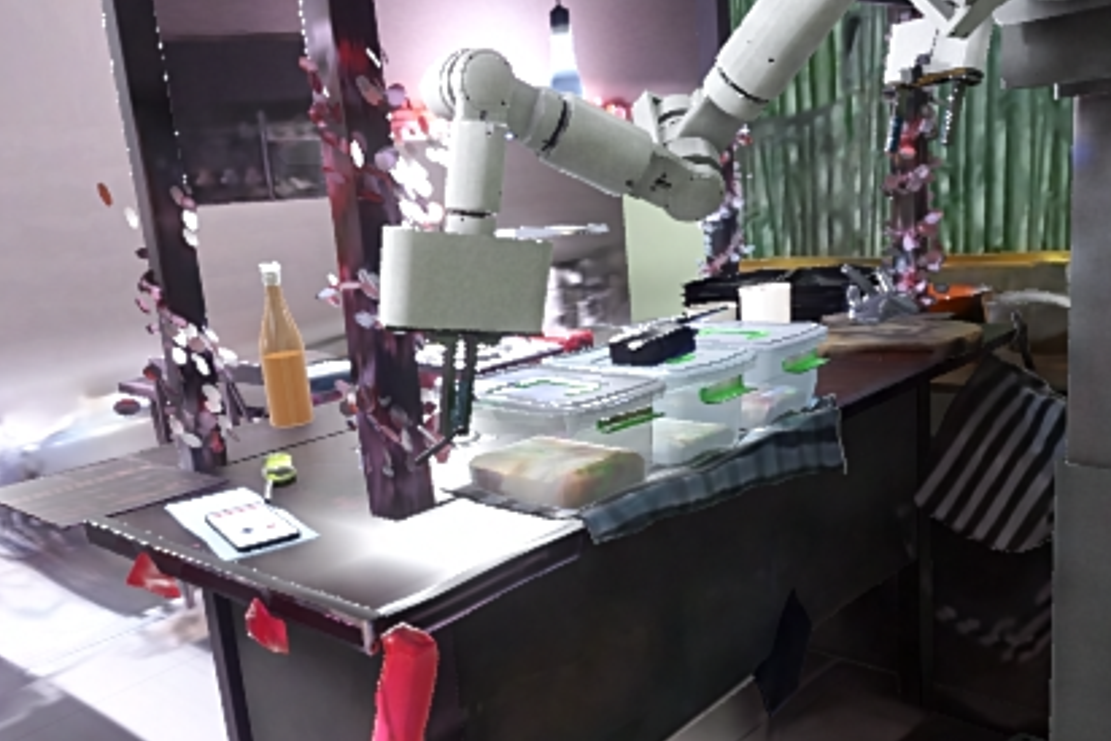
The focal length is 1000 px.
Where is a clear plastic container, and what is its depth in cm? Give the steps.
Pixel: (529, 456)
Edges: (466, 463), (652, 449)
Apparent size = √((652 − 466)² + (463 − 449)²) = 187 px
Physical size ≈ 22.7 cm
Depth = focal length × physical size ÷ apparent size = 1000 × 22.7 ÷ 187 = 121.4 cm
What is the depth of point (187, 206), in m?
1.434
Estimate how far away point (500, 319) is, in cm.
93.6
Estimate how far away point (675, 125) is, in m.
1.071
